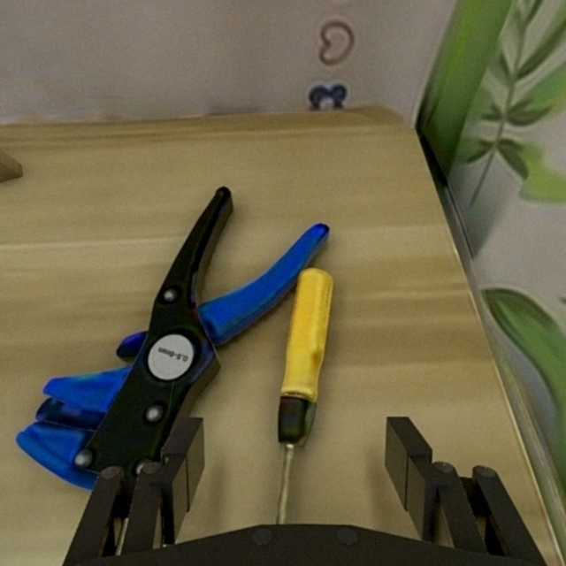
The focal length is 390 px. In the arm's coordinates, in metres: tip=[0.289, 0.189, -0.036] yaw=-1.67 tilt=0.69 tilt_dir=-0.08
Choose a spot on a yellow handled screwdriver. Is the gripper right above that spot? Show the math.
Yellow handled screwdriver: pixel (315, 320)
Spot straight below the gripper: (293, 467)
Gap right in the image ≈ 0.011 m
Gap up in the image ≈ 0.064 m
Image right, in the arm's axes = (cos(yaw), sin(yaw)) = (cos(-1.67), sin(-1.67)) = (-0.099, -0.995)
Image up, in the arm's axes = (-sin(yaw), cos(yaw)) = (0.995, -0.099)
Move = gap right × image right + gap up × image up = 0.011 × (-0.099, -0.995) + 0.064 × (0.995, -0.099) = (0.063, -0.017) m
Target = tip + move = (0.289, 0.189) + (0.063, -0.017) = (0.352, 0.172) m
Distance to move = √(0.063² + (-0.017)²) = 0.065 m
Lined up (within 0.02 m)? 0.065 ≥ 0.02, so no
